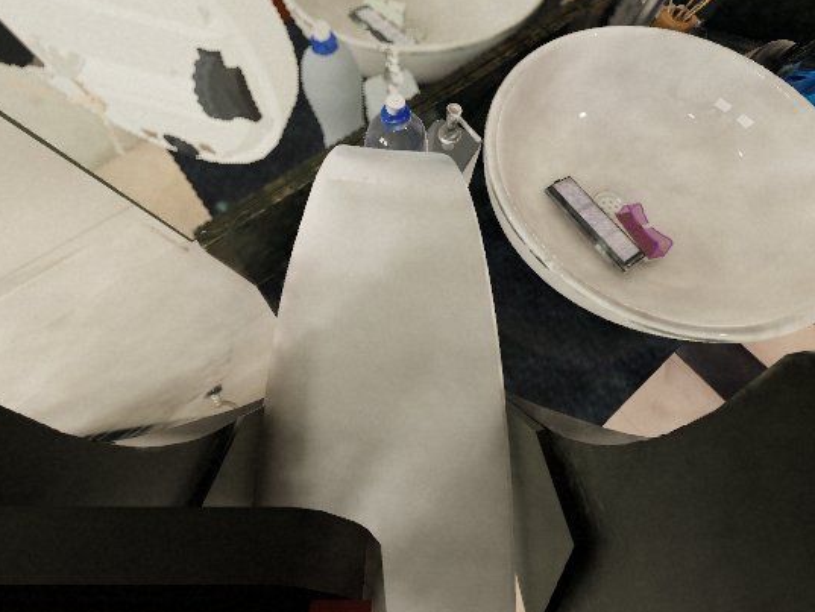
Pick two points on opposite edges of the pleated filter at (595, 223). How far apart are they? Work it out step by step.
Actual size: about 15.0 cm
Edges: (556, 180), (634, 265)
Size in the image = sqrt((634 - 556)^2 + (265 - 180)^2) = 115 px
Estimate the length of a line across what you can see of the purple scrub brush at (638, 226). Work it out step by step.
Actual size: about 8.2 cm
Edges: (622, 207), (663, 256)
Size in the image = sqrt((663 - 622)^2 + (256 - 207)^2) = 64 px
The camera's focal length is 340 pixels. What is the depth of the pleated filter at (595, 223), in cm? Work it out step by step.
Distance from the camera = focal length * actual size / size in the image = 340 * 15.0 / 115 = 44.3 cm
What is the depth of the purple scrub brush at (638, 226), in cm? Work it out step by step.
Distance from the camera = focal length * actual size / size in the image = 340 * 8.2 / 64 = 43.6 cm
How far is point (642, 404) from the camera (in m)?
1.172
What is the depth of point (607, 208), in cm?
50.6
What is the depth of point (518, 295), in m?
0.468
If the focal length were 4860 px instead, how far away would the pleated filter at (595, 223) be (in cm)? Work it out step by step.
Distance from the camera = focal length * actual size / size in the image = 4860 * 15.0 / 115 = 633.9 cm
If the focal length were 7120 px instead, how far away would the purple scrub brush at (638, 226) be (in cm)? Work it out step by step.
Distance from the camera = focal length * actual size / size in the image = 7120 * 8.2 / 64 = 912.2 cm
